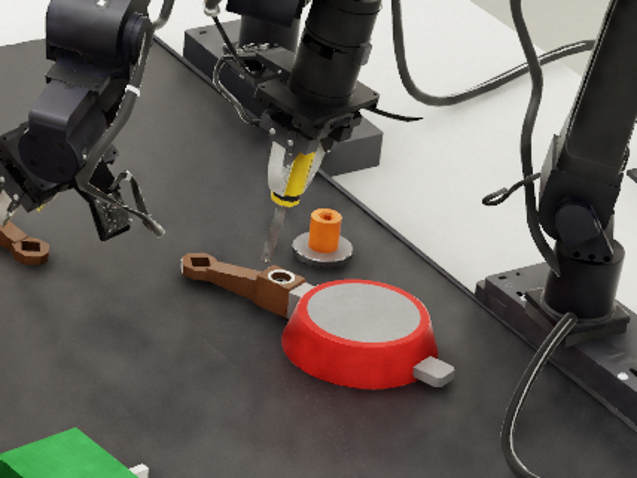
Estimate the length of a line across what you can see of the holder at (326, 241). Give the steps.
Physical size ≈ 4.8 cm
Opposite edges: (311, 218), (329, 267)
Size in pixels = √((329 - 311)² + (267 - 218)²) = 52 px
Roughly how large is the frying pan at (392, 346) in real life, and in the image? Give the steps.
Physical size ≈ 13.3 cm
Opposite edges: (282, 334), (434, 334)
Size in pixels = 434 - 282 = 152 px
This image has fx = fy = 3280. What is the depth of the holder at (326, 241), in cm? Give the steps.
Distance from the camera = focal length · physical size / size in pixels = 3280 · 4.8 / 52 = 302.8 cm
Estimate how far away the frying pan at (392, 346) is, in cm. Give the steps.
Distance from the camera = focal length · physical size / size in pixels = 3280 · 13.3 / 152 = 287.0 cm
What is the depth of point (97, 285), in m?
2.97
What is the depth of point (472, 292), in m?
3.00
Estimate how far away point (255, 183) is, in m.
3.16
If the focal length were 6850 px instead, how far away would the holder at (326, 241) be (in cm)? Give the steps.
Distance from the camera = focal length · physical size / size in pixels = 6850 · 4.8 / 52 = 632.3 cm
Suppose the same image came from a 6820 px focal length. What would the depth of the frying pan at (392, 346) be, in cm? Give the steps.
Distance from the camera = focal length · physical size / size in pixels = 6820 · 13.3 / 152 = 596.8 cm
